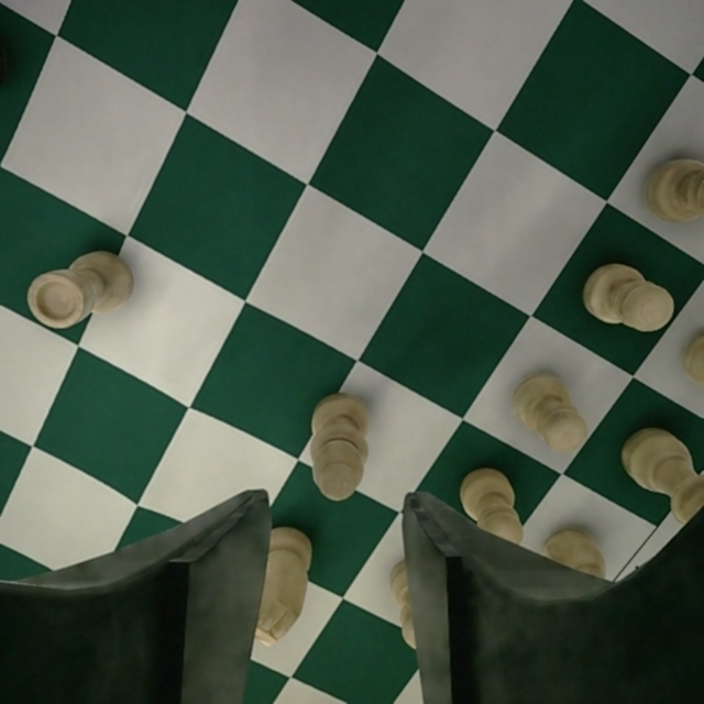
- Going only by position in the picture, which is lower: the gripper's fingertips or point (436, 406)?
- In the picture, the gripper's fingertips appear lower than point (436, 406).
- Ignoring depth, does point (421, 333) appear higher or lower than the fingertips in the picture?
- Point (421, 333) is higher in the picture.
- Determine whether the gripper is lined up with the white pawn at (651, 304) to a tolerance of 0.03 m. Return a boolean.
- False
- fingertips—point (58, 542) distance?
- I'd put it at 0.119 m.
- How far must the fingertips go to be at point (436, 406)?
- I estimate 0.064 m.
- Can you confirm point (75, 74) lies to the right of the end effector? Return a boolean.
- False
